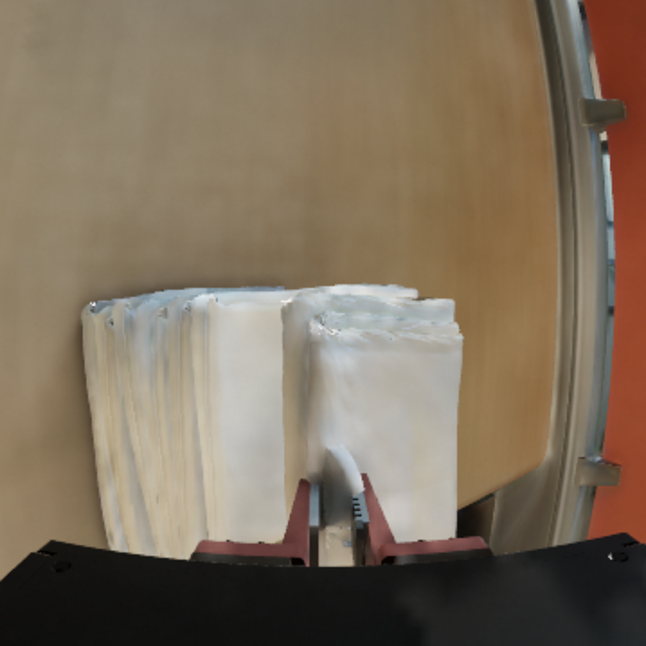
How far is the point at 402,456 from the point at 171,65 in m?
0.304

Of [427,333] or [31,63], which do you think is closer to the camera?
[427,333]

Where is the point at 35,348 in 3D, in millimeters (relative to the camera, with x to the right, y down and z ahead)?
(-180, 17, 260)

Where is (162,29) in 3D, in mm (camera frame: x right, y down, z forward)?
(-120, -218, 293)

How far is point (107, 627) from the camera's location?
65 millimetres

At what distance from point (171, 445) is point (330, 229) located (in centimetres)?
22.7

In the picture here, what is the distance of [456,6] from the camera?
1.696ft

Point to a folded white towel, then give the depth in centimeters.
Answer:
(155, 407), 26.3 centimeters

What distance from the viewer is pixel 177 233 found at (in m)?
0.318

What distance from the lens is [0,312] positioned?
0.805ft

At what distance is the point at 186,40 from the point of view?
306 mm

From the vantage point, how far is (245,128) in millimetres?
345

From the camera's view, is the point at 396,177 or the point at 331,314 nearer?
the point at 331,314

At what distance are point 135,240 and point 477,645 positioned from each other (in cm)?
30.1

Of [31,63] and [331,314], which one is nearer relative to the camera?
[331,314]

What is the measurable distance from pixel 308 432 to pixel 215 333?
0.333 ft

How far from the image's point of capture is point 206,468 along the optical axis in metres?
0.256

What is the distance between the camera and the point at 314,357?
170 mm
